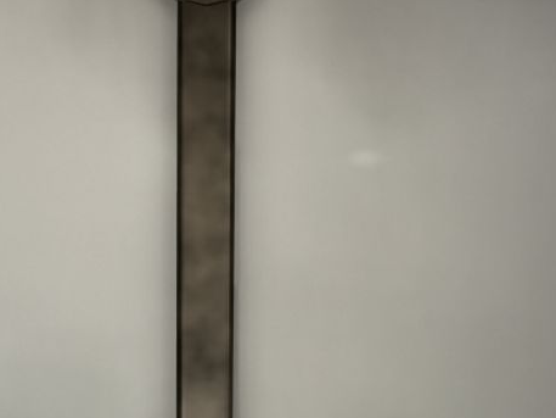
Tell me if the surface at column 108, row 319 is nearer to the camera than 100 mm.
No.
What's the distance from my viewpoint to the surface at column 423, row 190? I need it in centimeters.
Looks like 16.5 cm.
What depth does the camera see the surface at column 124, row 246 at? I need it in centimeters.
Close to 16.3 cm.
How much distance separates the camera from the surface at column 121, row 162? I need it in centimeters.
It's 16.2 cm away.
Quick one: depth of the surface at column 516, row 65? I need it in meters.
It's roughly 0.164 m from the lens.
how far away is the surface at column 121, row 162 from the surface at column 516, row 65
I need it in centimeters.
Estimated: 7.8 cm.
